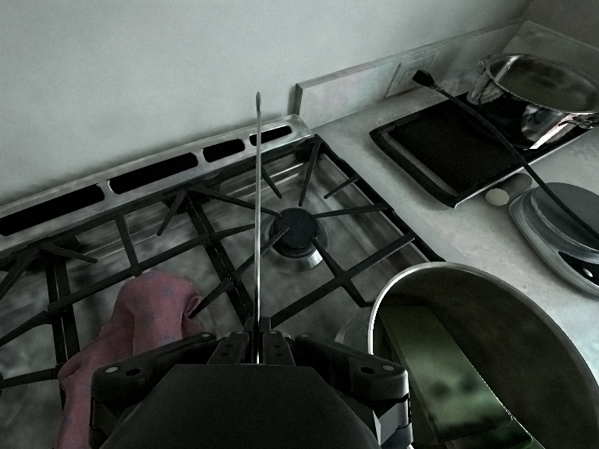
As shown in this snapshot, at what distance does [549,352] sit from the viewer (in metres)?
0.243

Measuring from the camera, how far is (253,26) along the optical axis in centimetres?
34.8

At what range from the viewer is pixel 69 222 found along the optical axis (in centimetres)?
31.5

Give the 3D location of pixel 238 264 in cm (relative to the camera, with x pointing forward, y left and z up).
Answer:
(40.2, 10.9, -6.8)

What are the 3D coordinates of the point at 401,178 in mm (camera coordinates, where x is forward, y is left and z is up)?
(519, -193, 91)

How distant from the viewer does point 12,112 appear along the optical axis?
24.8 cm

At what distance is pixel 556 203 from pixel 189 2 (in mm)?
639

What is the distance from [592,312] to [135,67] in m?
0.737

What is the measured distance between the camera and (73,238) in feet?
1.040

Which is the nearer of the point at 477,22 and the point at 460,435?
the point at 460,435

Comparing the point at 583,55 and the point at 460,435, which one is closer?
the point at 460,435

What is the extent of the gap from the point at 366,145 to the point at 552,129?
0.328 metres

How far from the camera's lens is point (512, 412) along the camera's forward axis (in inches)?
10.31

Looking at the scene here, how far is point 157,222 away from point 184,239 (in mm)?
53

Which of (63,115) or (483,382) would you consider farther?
(63,115)

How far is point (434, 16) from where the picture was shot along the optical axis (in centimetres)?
56.2

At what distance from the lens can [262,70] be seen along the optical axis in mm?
409
